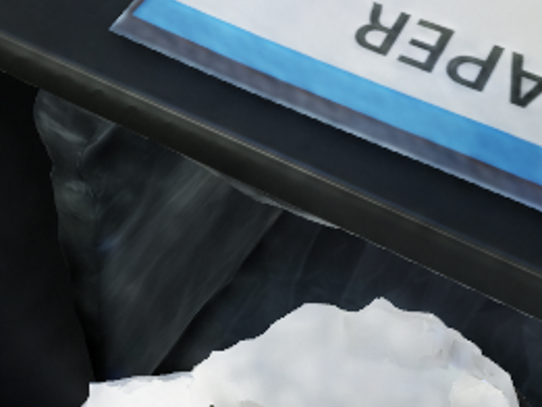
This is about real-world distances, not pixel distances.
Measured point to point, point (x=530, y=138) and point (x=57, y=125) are 174 mm apart.
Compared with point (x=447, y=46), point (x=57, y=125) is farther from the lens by 75 mm.
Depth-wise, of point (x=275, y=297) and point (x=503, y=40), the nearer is point (x=503, y=40).
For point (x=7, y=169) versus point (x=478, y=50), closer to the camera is point (x=478, y=50).
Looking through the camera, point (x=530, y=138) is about 242 mm away.
